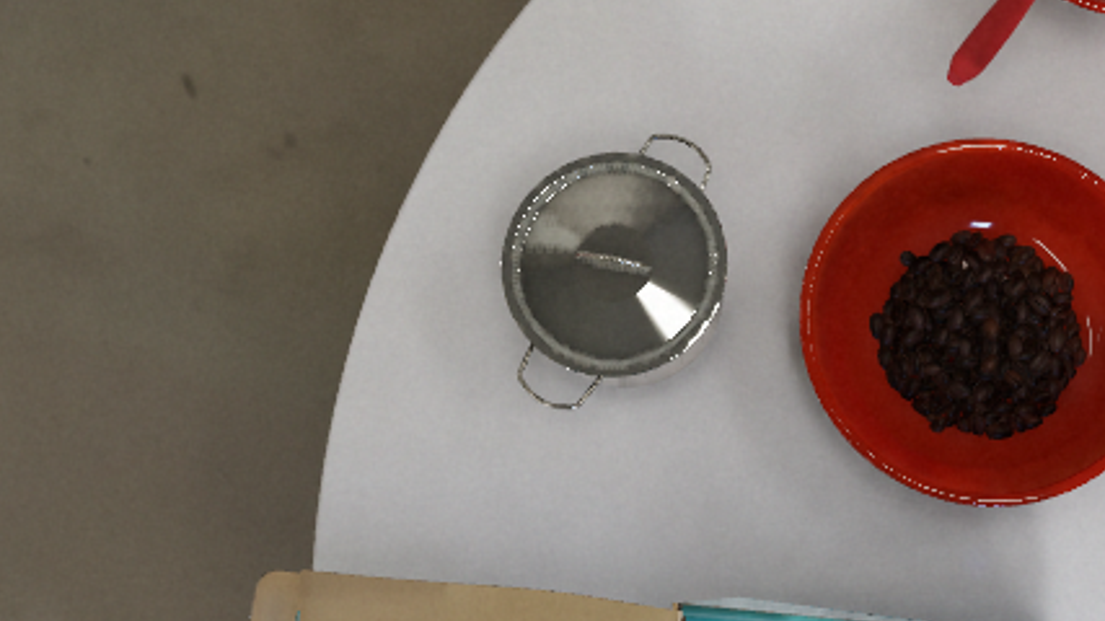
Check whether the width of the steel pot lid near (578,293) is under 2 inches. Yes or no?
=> No.
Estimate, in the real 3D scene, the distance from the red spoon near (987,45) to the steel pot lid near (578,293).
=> 8.2 inches.
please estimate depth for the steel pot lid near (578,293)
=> 32.1 inches.
